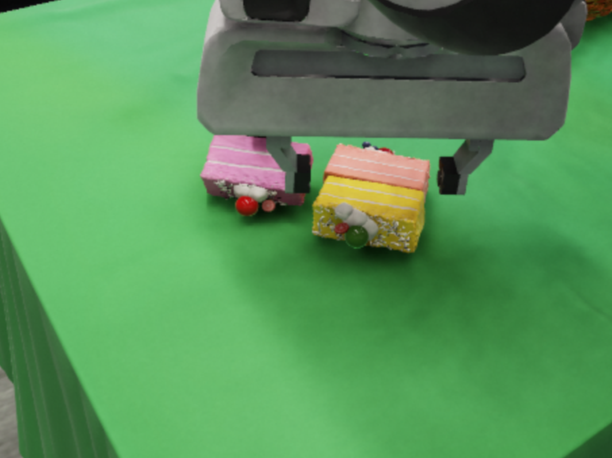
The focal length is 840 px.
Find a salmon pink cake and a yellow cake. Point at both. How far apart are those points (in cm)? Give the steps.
Salmon pink cake: at (357, 160), depth: about 54.4 cm
Yellow cake: at (403, 218), depth: about 49.5 cm
Offset in the image plane: about 4.2 cm
Depth offset = 54.4 - 49.5 = 4.9 cm
Distance = sqrt(offset in the image plane^2 + depth offset^2) = sqrt(4.2^2 + 4.9^2) = 6.5 cm
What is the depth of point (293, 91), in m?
0.437
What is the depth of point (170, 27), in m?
0.747
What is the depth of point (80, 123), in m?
0.612
